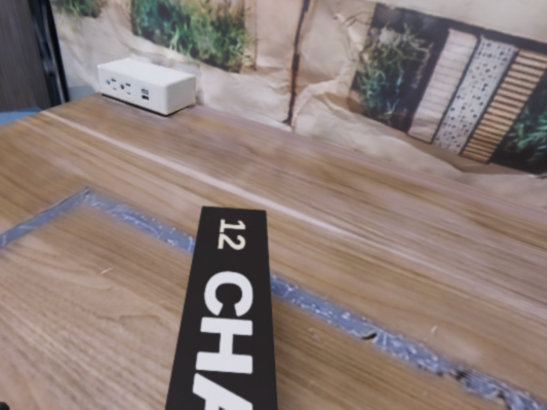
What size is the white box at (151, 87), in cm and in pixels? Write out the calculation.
Actual size ≈ 15.7 cm
Edges: (97, 73), (195, 100)
Size in the image = √((195 − 97)² + (100 − 73)²) = 102 px
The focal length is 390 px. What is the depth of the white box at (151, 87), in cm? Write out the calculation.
Depth = focal length × actual size ÷ size in the image = 390 × 15.7 ÷ 102 = 60.0 cm
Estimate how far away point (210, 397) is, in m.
0.153
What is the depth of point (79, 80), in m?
0.810
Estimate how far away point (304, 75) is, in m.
0.496
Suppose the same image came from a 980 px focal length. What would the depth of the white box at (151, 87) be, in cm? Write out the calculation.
Depth = focal length × actual size ÷ size in the image = 980 × 15.7 ÷ 102 = 150.8 cm
